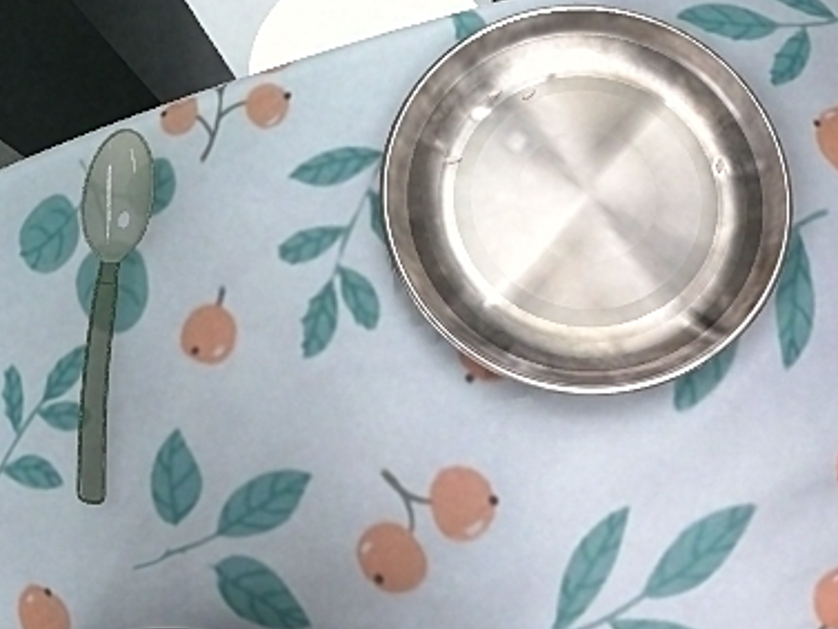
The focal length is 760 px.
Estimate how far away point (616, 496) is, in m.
0.234
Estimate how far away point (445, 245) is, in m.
0.254
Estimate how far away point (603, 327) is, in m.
0.247
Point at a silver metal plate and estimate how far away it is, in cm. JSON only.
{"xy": [610, 261], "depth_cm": 25.2}
